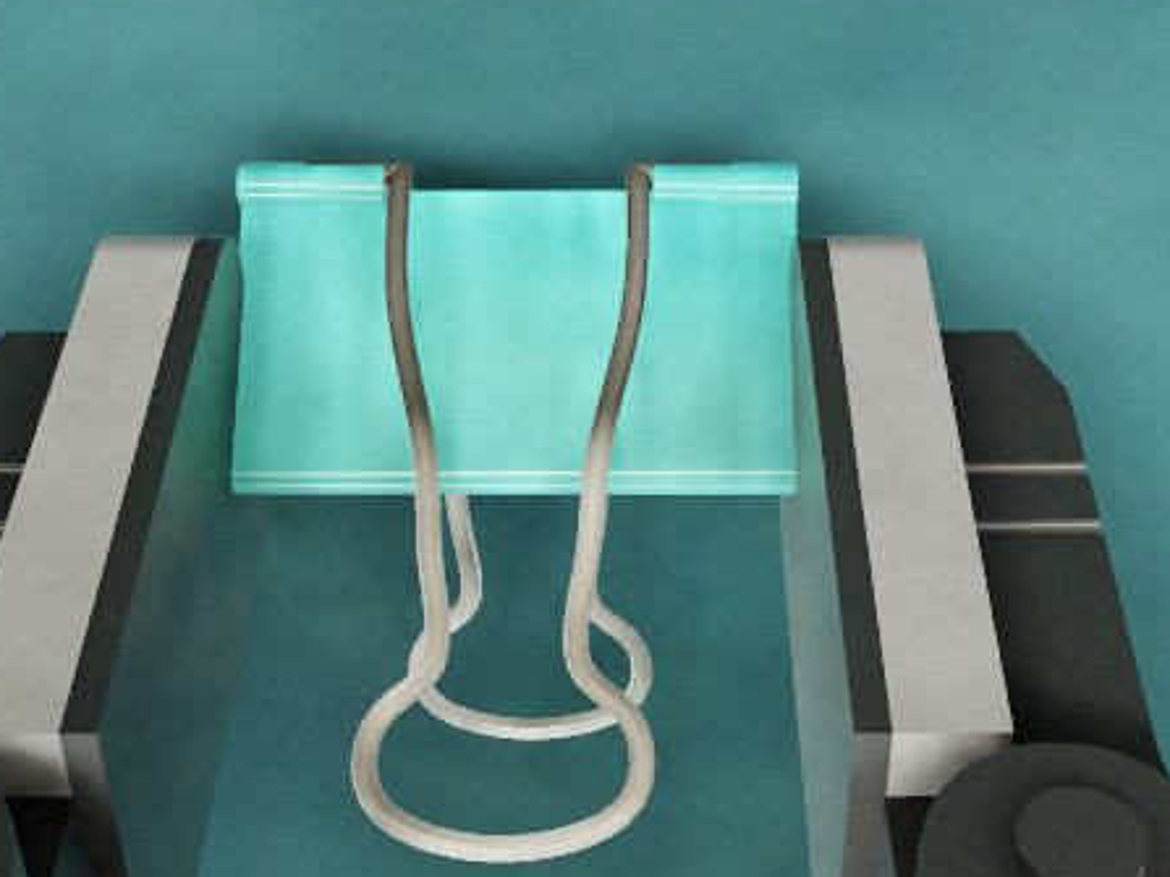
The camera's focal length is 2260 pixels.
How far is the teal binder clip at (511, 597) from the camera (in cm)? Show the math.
Real span ≈ 3.7 cm
Endpoints: (509, 860), (515, 191)
Apparent span = √((515 − 509)² + (860 − 191)²) = 669 px
Depth = focal length × real span ÷ apparent span = 2260 × 3.7 ÷ 669 = 12.5 cm
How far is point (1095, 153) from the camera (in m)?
0.14
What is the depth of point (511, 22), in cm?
14.2
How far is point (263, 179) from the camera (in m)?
0.13
